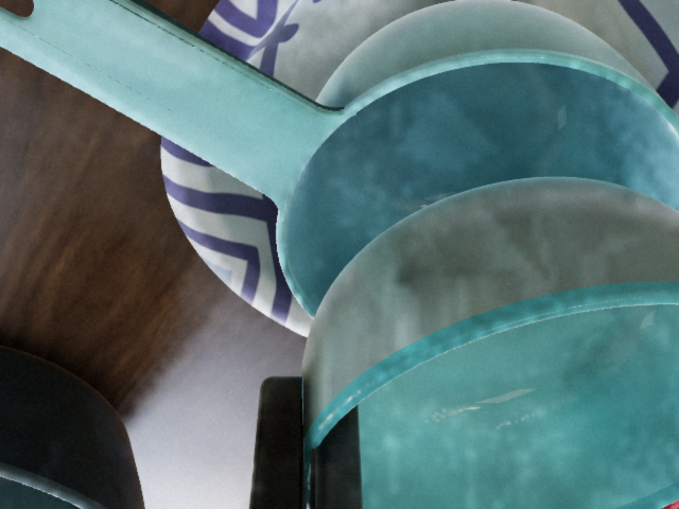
Q1. Looking at this photo, would you say the spot at pixel column 177, row 392 is nearer to the camera than the spot at pixel column 54, row 420?
A1. No

Q2. What distance separates the spot at pixel column 177, row 392 from the spot at pixel column 183, row 73 (inches)?
A2. Approximately 8.0 inches

Q3. Estimate the distance between the camera and the spot at pixel column 10, row 95. Use inches.
A3. Approximately 7.4 inches

Q4. the spot at pixel column 564, row 56 vs the spot at pixel column 552, row 174, which is further away
A4. The spot at pixel column 552, row 174

Q5. What's the depth to the spot at pixel column 183, row 73 (inches)?
A5. Approximately 4.8 inches

